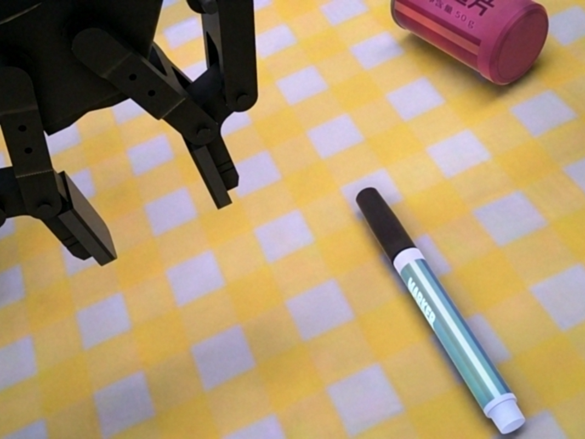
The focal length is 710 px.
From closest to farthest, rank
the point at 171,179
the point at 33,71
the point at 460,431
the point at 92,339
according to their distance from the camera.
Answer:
1. the point at 33,71
2. the point at 460,431
3. the point at 92,339
4. the point at 171,179

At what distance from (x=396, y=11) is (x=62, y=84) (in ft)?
0.919

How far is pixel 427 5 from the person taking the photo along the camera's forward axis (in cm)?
42.6

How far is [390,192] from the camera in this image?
1.316 ft

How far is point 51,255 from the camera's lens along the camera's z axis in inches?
17.14

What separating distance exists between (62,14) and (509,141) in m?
0.273

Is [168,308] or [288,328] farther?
[168,308]

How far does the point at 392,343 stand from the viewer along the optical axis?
346 millimetres

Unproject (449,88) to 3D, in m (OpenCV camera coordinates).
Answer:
(0.098, -0.081, 0.438)

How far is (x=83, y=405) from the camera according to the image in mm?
368

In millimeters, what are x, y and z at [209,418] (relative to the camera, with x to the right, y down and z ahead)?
(-40, 97, 346)

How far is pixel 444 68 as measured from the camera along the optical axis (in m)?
0.449

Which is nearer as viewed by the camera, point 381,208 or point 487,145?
point 381,208

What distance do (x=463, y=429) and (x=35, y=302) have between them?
253 millimetres

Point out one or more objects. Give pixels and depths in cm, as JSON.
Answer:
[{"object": "marker", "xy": [501, 404], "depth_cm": 30.1}]

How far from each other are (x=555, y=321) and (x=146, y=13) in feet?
0.764

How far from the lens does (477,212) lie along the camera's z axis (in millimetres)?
379

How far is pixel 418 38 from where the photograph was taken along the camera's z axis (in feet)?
1.549
